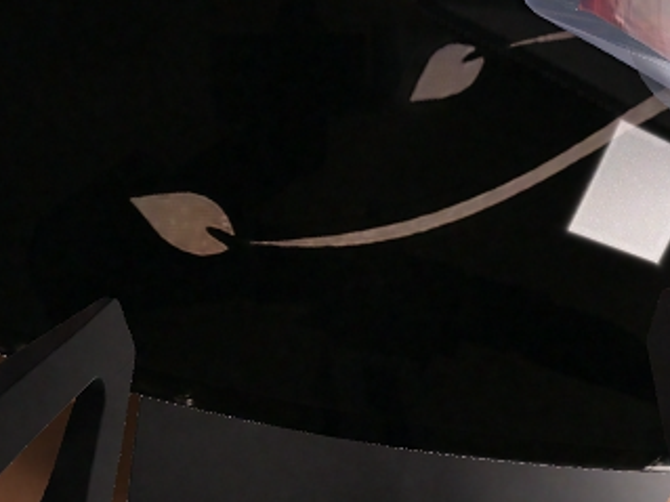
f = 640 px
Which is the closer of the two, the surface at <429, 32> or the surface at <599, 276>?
surface at <429, 32>
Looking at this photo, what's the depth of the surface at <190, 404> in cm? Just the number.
31.3
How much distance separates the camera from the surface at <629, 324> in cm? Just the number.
31.1
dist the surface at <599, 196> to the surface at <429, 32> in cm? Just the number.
11.2
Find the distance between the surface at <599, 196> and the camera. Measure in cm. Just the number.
27.9
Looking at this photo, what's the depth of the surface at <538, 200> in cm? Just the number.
27.8
